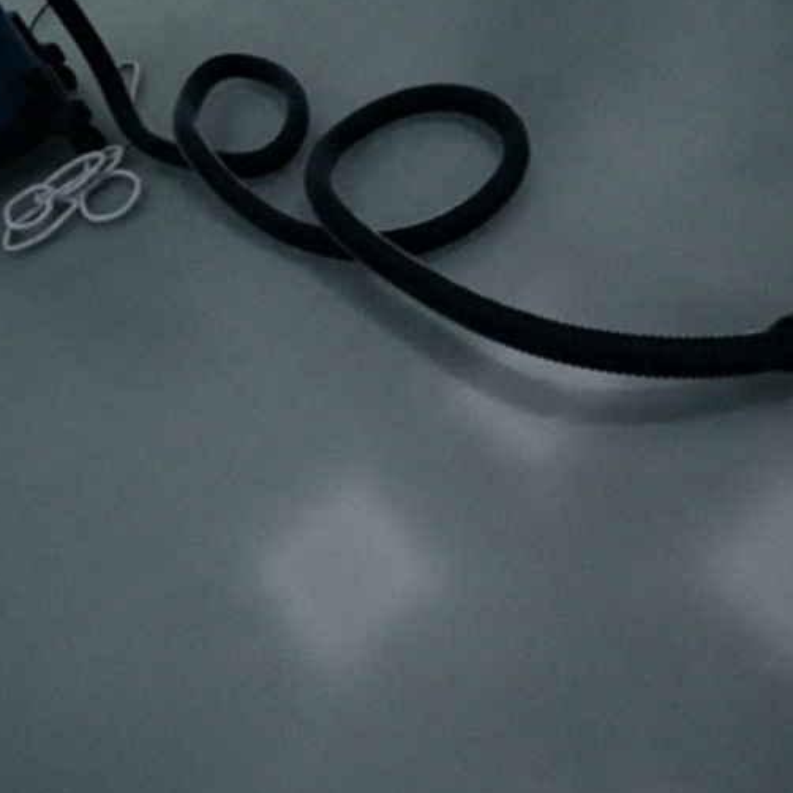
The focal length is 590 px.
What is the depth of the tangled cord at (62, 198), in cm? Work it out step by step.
Actual size ≈ 19.9 cm
Edges: (4, 217), (134, 175)
Size in pixels = √((134 − 4)² + (217 − 175)²) = 137 px
Depth = focal length × actual size ÷ size in pixels = 590 × 19.9 ÷ 137 = 85.7 cm
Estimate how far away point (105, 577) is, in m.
0.56
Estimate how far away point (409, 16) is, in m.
1.03
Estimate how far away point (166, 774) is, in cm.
45.5
